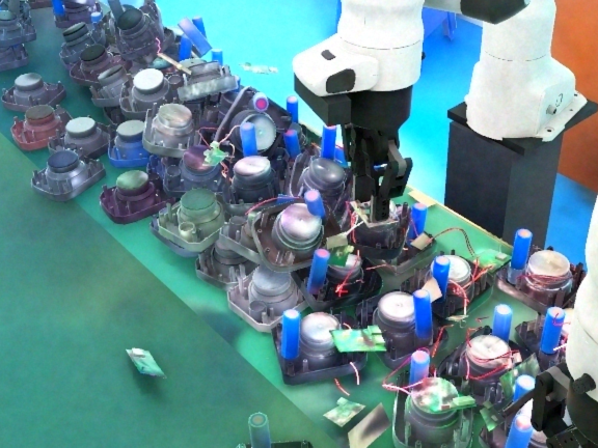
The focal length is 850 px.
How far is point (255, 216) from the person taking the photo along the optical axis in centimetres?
110.3

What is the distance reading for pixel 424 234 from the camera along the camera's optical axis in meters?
1.150

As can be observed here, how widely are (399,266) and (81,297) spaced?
0.442 meters

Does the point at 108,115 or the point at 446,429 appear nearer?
the point at 446,429

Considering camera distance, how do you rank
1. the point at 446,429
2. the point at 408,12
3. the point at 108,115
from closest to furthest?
the point at 408,12, the point at 446,429, the point at 108,115

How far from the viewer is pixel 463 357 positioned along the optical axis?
3.334 ft

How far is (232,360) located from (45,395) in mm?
231

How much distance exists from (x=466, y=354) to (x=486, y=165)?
1.774 feet

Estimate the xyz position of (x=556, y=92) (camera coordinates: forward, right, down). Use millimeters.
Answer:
(1412, 432, -220)

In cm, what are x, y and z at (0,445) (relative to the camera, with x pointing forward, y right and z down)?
(98.5, -34.6, 25.7)

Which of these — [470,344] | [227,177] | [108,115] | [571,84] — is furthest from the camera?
[108,115]

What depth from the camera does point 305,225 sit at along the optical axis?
1074 millimetres

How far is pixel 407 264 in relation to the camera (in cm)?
117.5

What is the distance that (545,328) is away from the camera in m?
0.989

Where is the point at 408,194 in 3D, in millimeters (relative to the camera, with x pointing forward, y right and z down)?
(1314, 170, -46)

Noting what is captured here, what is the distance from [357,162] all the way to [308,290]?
21.2 cm

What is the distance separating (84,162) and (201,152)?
267mm

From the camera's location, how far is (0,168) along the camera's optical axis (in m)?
1.439

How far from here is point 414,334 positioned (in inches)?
41.46

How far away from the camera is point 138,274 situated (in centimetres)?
120.7

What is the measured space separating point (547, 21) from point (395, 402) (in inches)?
26.52

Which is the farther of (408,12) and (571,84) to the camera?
(571,84)

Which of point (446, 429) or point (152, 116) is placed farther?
point (152, 116)
